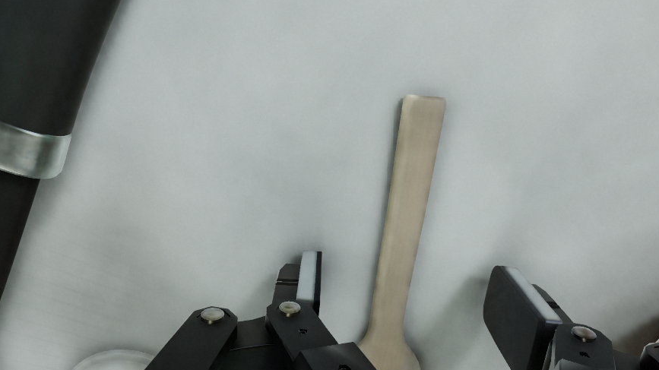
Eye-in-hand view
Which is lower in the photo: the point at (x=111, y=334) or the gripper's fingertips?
the point at (x=111, y=334)
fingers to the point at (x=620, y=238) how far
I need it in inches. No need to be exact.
3 inches
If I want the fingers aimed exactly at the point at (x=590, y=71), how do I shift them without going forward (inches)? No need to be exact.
2 inches right / 3 inches up
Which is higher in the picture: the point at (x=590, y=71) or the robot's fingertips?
the point at (x=590, y=71)
